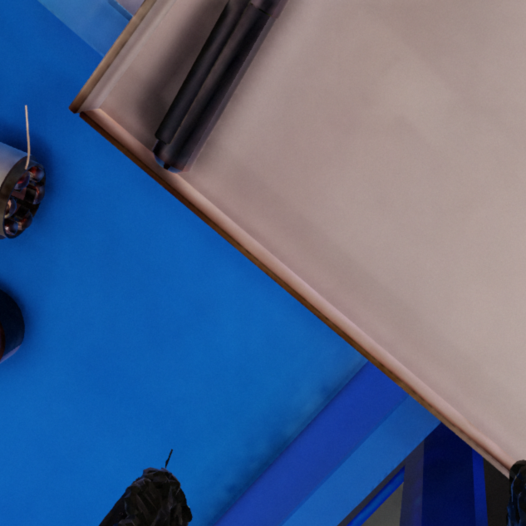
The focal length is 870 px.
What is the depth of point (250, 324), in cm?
37.2
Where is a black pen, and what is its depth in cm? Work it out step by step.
Pixel: (177, 131)
Edges: (192, 64), (235, 89)
Size in pixels = sqrt((235 - 192)^2 + (89 - 64)^2) = 50 px
Physical size: about 1.3 cm
Distance = focal length * physical size / size in pixels = 870 * 1.3 / 50 = 22.6 cm
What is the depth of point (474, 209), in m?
0.229
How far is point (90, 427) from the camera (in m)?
0.394
